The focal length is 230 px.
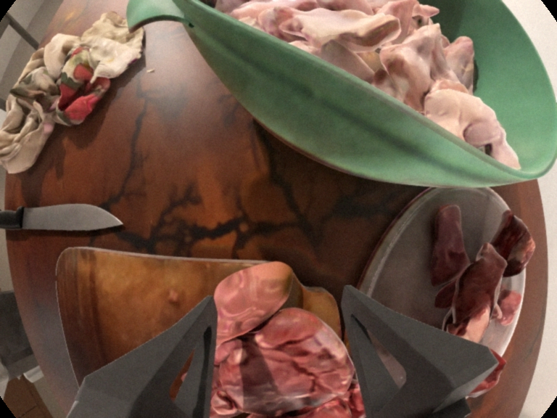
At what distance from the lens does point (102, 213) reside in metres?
0.163

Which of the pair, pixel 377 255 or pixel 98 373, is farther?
pixel 377 255

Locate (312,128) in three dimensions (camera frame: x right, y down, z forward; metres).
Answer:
(0.012, -0.028, 0.077)

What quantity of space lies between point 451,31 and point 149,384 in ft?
1.115

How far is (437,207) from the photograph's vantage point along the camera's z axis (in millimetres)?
179

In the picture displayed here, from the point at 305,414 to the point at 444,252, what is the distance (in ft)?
0.561

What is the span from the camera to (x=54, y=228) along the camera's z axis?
0.508ft

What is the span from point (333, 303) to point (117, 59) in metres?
0.308

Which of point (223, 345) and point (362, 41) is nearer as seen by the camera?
point (362, 41)

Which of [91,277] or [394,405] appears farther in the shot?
[91,277]

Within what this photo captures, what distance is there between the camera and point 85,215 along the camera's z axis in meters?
0.161

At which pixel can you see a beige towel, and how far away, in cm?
(91,62), 15.3 cm

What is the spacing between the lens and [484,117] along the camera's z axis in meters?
0.081

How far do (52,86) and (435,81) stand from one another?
362 millimetres

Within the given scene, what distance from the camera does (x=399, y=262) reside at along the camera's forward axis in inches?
6.75

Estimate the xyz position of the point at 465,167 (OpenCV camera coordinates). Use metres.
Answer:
(0.059, -0.013, 0.055)

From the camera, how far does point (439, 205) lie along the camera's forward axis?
0.180 m

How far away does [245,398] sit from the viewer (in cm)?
10.9
